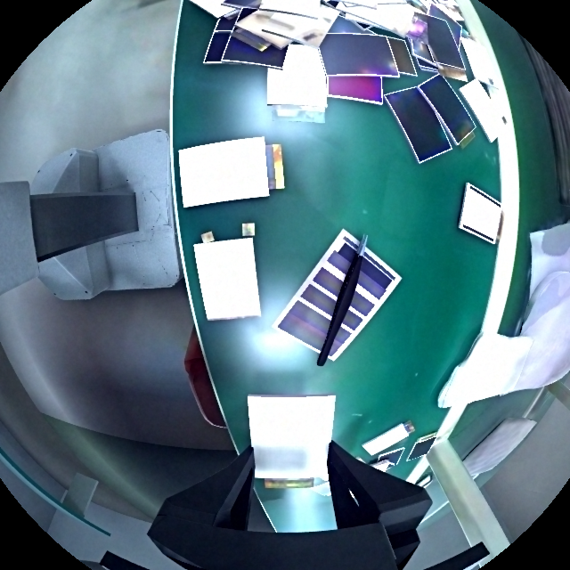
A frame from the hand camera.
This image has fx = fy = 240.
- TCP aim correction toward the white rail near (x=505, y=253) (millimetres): right: 251 / up: 131
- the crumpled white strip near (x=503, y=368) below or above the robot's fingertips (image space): above
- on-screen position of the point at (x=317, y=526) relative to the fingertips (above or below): below
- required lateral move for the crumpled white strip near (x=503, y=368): right
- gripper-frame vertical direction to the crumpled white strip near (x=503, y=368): down
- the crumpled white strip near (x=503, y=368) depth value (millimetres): 222
